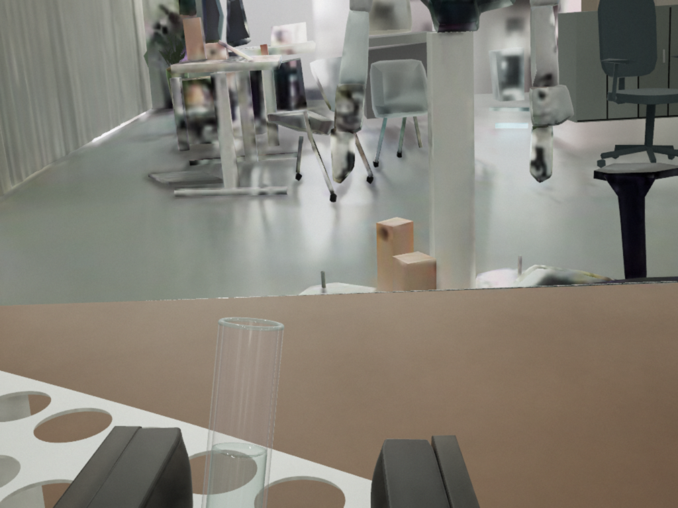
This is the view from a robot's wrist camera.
Of the clear test tube at 246,478 and the spot at pixel 46,378, the shallower in depth is the clear test tube at 246,478.
The spot at pixel 588,350 has a depth from the camera of 21.0 in.
The spot at pixel 442,335 and the clear test tube at 246,478 are 15.9 in apart.
From where the picture was taken, the spot at pixel 8,354 is about 22.1 in away.
In camera coordinates, the spot at pixel 442,335 has a depth of 22.4 in.
The 3D distance between the spot at pixel 46,378 and the spot at pixel 588,350 comes to 14.0 in.
Measured from the camera, the spot at pixel 304,395 is 19.0 in away.
